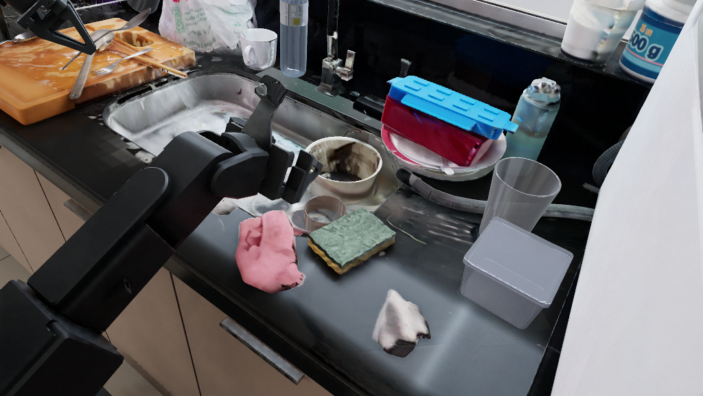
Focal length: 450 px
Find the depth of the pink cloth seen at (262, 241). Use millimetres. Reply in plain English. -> The estimated depth of the pink cloth seen at (262, 241) from the camera is 631 millimeters.
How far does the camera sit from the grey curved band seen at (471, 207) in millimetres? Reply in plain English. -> The distance from the camera to the grey curved band seen at (471, 207) comes out to 720 millimeters.
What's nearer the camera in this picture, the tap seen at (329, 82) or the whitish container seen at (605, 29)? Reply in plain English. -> Of the whitish container seen at (605, 29) and the tap seen at (329, 82), the one nearer the lens is the whitish container.
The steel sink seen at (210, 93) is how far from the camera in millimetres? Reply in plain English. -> Relative to the camera, the steel sink seen at (210, 93) sits at a depth of 1082 millimeters.
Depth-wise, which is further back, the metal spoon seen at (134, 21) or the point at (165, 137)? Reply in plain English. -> Given the metal spoon seen at (134, 21) and the point at (165, 137), the farther one from the lens is the point at (165, 137).
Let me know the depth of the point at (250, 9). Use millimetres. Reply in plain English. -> The point at (250, 9) lies at roughly 1042 millimeters from the camera.
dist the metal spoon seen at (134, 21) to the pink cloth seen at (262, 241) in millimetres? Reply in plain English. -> Measured in 3D, the distance from the metal spoon seen at (134, 21) to the pink cloth seen at (262, 241) is 468 millimeters.
